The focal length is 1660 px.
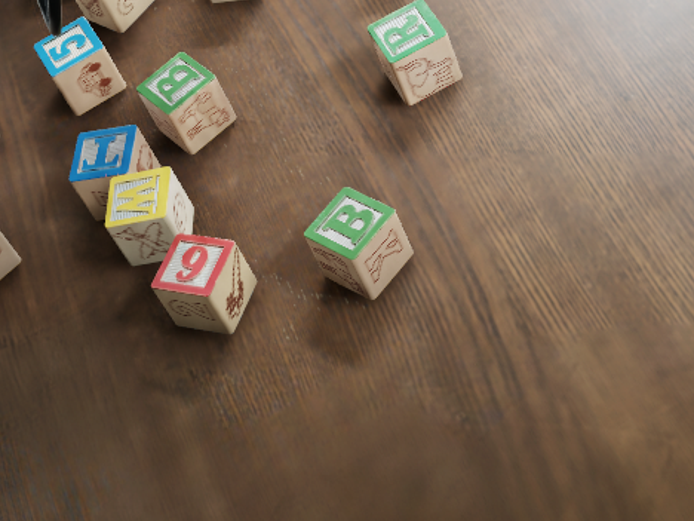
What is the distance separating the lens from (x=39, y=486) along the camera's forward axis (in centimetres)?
70.7

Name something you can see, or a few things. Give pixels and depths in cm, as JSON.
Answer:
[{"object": "wooden block", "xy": [203, 279], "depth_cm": 71.0}]

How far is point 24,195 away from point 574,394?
0.308 metres

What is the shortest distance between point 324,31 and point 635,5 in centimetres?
15.5

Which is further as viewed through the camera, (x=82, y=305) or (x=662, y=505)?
(x=82, y=305)

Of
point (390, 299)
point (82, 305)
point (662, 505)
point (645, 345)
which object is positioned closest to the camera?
point (662, 505)

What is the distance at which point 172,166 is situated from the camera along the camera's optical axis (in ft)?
2.619

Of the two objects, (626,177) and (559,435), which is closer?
(559,435)

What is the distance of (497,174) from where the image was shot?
0.735 meters

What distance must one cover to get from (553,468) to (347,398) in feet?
0.315

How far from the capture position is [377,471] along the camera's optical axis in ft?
2.168

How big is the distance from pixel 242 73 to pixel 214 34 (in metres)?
0.036

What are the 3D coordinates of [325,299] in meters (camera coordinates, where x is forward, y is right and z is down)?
(0.722, -0.009, 0.017)

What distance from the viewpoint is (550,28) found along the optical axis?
77.9 centimetres

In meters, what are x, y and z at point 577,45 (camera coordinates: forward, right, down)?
(0.767, 0.107, -0.100)

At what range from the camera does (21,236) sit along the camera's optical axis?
80.0 centimetres

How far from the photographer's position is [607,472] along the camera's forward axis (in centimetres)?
63.0

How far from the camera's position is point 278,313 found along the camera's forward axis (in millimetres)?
725
